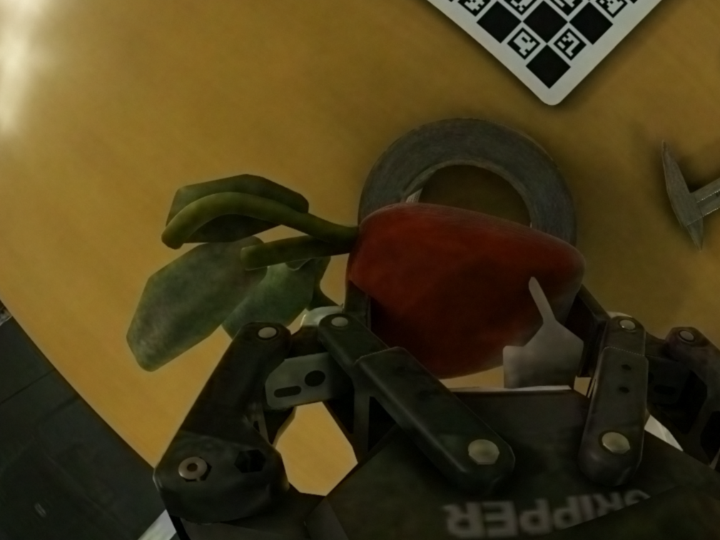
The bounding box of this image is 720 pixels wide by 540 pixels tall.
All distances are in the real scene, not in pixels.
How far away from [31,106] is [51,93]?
0.04m

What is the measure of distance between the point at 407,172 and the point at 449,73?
0.254ft

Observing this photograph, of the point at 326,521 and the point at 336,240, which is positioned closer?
the point at 326,521

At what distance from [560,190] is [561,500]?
197 mm

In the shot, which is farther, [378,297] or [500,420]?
[378,297]

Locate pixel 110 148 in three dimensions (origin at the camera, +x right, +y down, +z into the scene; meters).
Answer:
(-0.225, -0.111, 0.378)

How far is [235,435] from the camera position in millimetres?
81

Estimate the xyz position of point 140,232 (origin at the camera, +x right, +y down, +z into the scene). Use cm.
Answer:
(-19.7, -3.5, 39.4)

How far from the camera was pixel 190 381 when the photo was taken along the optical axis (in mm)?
430

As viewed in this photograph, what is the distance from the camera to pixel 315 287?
0.21 metres

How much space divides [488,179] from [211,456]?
25.5 cm

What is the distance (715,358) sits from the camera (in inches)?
3.97

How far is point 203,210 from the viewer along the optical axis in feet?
0.45

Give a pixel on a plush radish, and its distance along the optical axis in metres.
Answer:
(432, 282), 0.127 metres

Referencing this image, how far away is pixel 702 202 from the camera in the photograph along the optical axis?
235mm

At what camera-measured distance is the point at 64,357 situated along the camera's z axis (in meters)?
0.50

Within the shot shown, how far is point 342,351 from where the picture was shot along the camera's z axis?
0.358 ft

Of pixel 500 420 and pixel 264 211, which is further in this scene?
pixel 264 211
